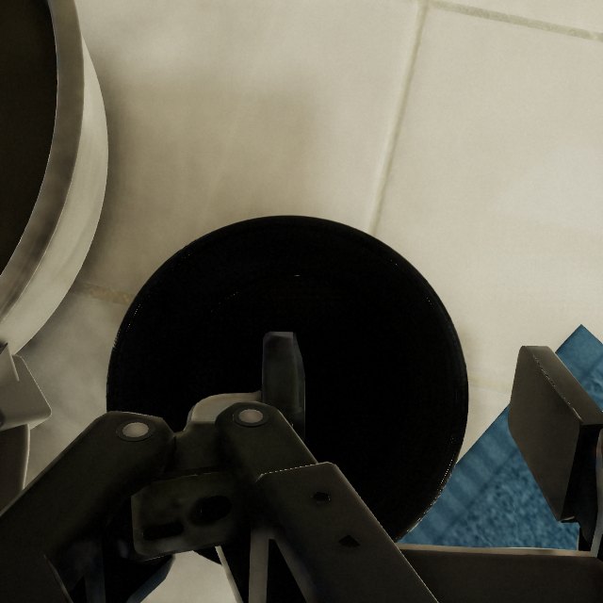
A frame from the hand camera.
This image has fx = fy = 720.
Operator: Estimate the distance from the camera to the spot at pixel [73, 26]. [centimetres] Round it. Reply in plain English.
Robot: About 16 centimetres from the camera.
Operator: Where along the depth axis is the spot at pixel [423, 74], counting from the camera (centimetres)? Round it. Reply in plain English.
Robot: Estimated at 22 centimetres.
Operator: From the camera, how far is the spot at pixel [564, 271] (centimetres)? Round it. Reply in plain English.
Robot: The camera is 21 centimetres from the spot at pixel [564, 271].
Operator: depth from camera for the spot at pixel [448, 43]
[centimetres] Round it. Reply in plain English.
Robot: About 22 centimetres from the camera.
